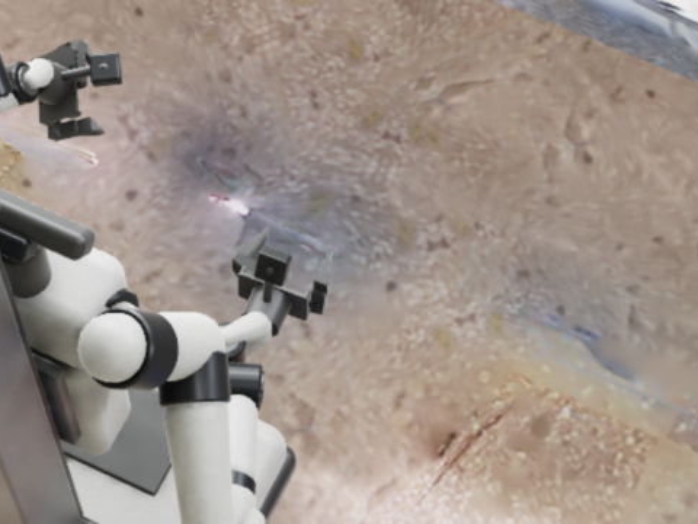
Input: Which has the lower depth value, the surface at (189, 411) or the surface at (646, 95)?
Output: The surface at (189, 411).
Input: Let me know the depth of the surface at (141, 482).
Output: 2.98 metres.
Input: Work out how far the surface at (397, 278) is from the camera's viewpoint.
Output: 3.37 metres.
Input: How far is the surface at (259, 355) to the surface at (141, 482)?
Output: 0.40 metres.
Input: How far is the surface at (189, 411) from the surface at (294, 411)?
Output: 0.82 metres.
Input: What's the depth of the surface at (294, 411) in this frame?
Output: 3.26 metres.
